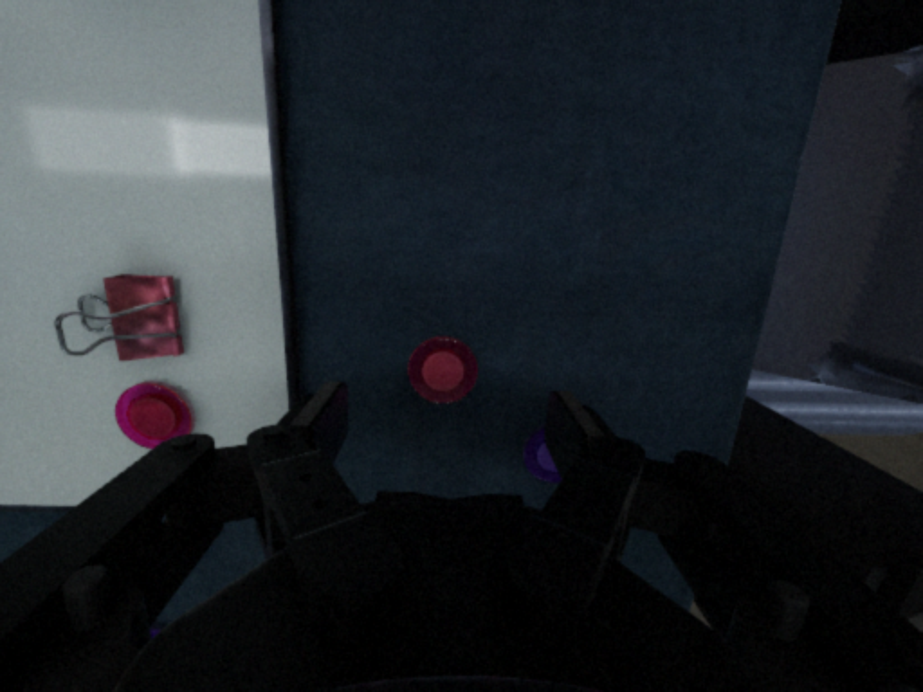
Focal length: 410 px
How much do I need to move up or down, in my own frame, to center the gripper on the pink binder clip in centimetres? 2.4 cm up
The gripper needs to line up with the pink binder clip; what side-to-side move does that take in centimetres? 11.8 cm left
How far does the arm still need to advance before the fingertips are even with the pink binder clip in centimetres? roughly 1.7 cm
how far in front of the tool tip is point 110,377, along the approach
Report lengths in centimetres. roughly 2.6 cm
